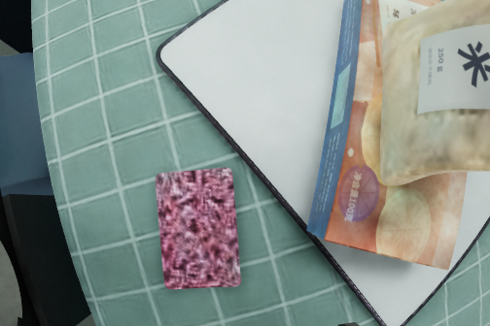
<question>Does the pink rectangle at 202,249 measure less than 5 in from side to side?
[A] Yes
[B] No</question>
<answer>A</answer>
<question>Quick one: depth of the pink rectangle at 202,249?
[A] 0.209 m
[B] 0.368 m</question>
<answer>A</answer>
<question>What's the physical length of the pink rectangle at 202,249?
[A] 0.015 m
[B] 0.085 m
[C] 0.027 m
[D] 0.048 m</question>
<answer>B</answer>
